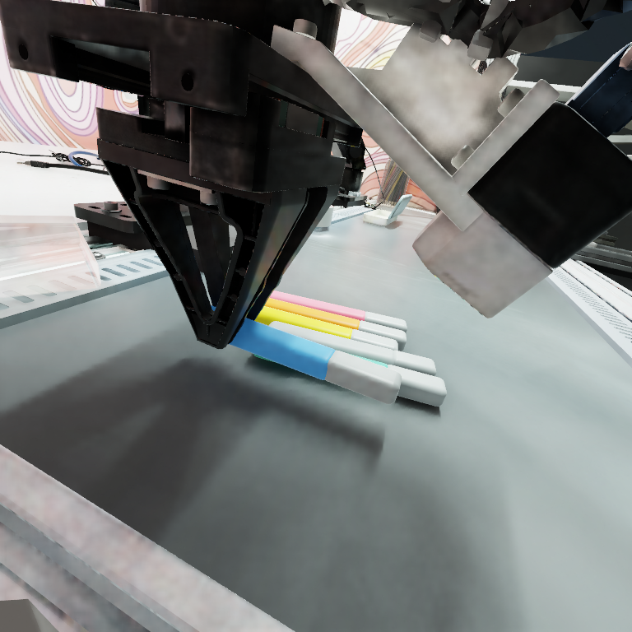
For point (198, 318) versus the pale case at (383, 214), the deeper object is the pale case at (383, 214).
Between point (363, 537) and point (28, 336), the one that lies farther from the camera is point (28, 336).
The range from the camera to point (16, 202) is 32.3 centimetres.
In the comparison between point (158, 611) and the blue highlighter at (314, 362), the closer to the camera is point (158, 611).
Between point (425, 191) and point (436, 434), the nearer to the camera turns out to be point (425, 191).
